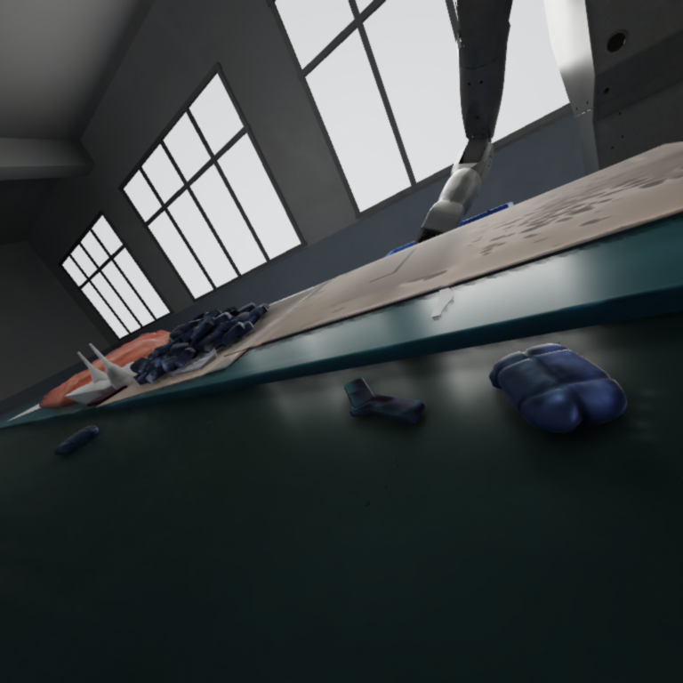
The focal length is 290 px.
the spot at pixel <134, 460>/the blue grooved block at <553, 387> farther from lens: the spot at pixel <134, 460>
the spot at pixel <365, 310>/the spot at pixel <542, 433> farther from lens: the spot at pixel <365, 310>
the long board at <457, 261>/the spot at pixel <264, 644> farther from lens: the long board at <457, 261>
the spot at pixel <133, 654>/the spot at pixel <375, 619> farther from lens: the spot at pixel <133, 654>
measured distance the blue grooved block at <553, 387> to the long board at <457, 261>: 0.243 m
